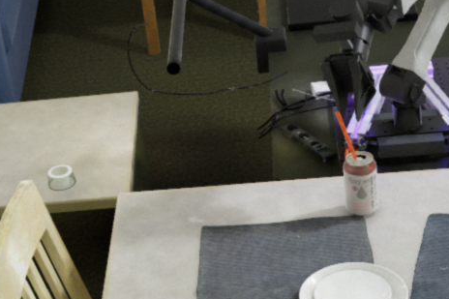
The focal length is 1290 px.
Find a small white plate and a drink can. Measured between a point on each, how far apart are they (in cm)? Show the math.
Small white plate: at (336, 288), depth ≈ 236.4 cm
Drink can: at (359, 169), depth ≈ 252.6 cm
Difference across the image ≈ 22.2 cm
Depth difference = 252.6 - 236.4 = 16.2 cm
Distance = √(difference across the image² + depth difference²) = √(22.2² + 16.2²) = 27.5 cm
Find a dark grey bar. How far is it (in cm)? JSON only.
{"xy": [330, 154], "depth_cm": 282.1}
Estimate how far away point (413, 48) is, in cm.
273.8
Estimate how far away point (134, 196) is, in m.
2.75
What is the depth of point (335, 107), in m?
3.00
